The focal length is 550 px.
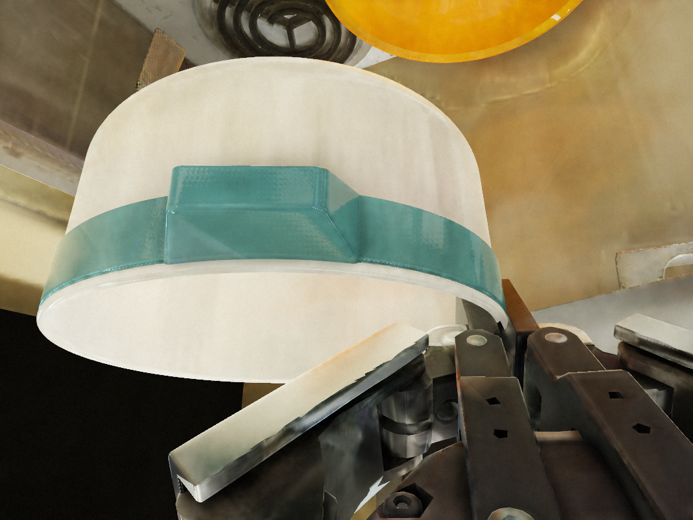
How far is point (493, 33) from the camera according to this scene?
355 mm

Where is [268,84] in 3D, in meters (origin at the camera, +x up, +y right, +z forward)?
(0.038, -0.017, 0.119)

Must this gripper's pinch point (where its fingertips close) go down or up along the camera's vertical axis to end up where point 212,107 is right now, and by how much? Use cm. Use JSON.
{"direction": "up", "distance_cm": 4.7}

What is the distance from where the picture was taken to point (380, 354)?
0.365 feet

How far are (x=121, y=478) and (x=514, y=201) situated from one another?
0.297 metres

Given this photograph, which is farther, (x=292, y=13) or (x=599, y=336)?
(x=292, y=13)

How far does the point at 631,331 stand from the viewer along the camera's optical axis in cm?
11.3

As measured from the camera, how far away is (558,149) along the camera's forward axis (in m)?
0.352

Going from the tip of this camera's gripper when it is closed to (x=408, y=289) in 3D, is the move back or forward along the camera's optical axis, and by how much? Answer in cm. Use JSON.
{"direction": "forward", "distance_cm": 3.8}

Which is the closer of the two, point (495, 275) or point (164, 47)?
point (495, 275)

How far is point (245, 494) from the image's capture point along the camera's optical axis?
0.282 feet

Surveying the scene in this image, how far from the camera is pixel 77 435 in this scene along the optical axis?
309mm

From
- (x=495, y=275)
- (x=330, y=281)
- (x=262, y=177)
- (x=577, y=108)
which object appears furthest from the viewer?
(x=577, y=108)

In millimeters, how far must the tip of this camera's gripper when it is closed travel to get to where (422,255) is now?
65

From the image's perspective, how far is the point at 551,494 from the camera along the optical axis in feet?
0.237

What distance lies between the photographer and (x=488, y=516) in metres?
0.070

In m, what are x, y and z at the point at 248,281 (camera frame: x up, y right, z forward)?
(-0.008, -0.039, 0.220)

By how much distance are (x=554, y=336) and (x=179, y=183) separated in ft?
0.282

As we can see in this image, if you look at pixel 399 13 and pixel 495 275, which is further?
pixel 399 13

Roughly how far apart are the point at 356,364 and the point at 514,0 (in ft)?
1.057

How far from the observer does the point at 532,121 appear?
36.8cm

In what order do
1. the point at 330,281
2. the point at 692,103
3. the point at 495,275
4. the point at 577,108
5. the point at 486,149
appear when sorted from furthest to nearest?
the point at 486,149
the point at 577,108
the point at 692,103
the point at 330,281
the point at 495,275

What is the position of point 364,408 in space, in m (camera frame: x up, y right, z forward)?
(-0.030, 0.004, 0.109)

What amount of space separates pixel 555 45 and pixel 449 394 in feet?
1.102

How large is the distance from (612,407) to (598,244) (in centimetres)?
25.7

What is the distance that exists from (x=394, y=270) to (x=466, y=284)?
0.021 meters

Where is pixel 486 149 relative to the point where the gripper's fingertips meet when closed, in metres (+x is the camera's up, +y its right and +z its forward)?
(0.092, 0.057, 0.212)
